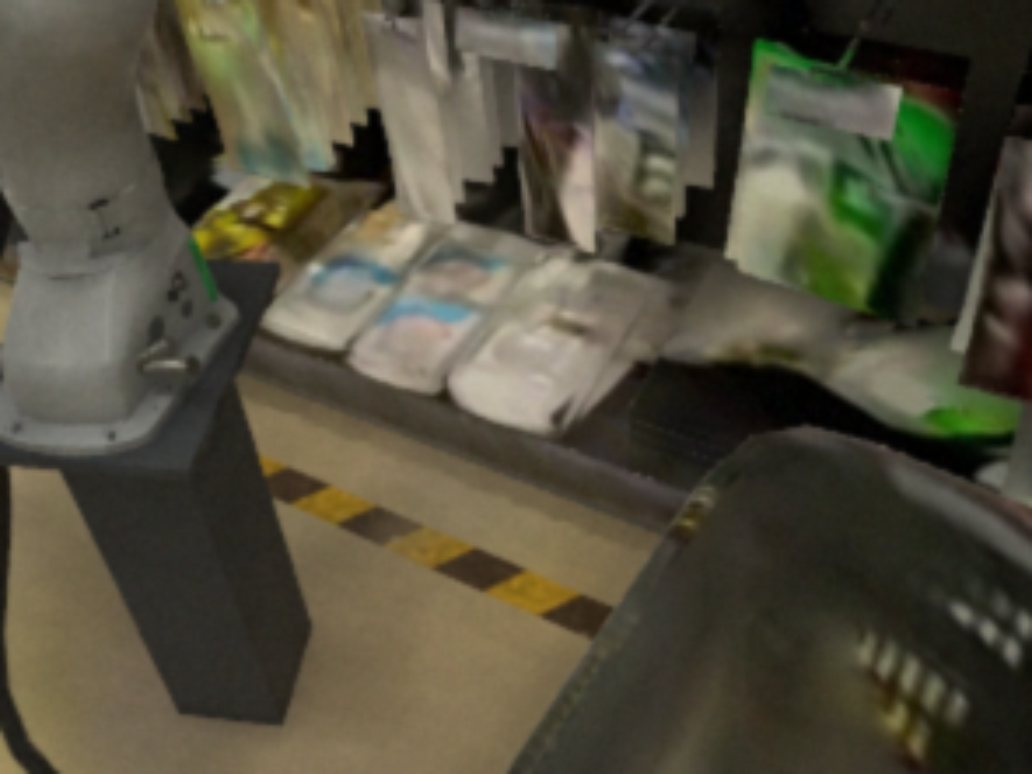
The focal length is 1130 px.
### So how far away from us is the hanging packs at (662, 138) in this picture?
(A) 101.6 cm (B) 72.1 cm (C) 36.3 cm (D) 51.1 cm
A

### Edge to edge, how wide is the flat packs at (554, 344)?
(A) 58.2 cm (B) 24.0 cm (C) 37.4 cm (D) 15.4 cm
D

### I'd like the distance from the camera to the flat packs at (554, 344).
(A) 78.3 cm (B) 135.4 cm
B

